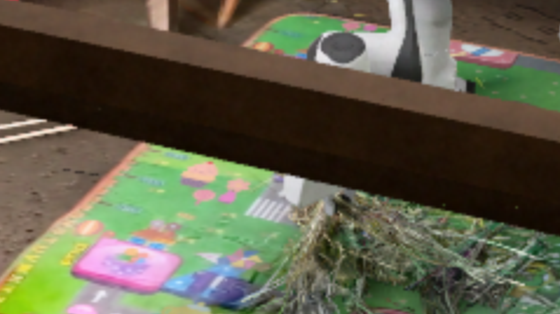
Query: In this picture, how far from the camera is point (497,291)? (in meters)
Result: 2.55
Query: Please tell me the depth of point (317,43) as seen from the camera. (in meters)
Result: 2.51
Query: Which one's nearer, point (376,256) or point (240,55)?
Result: point (240,55)
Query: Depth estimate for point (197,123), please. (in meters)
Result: 1.01
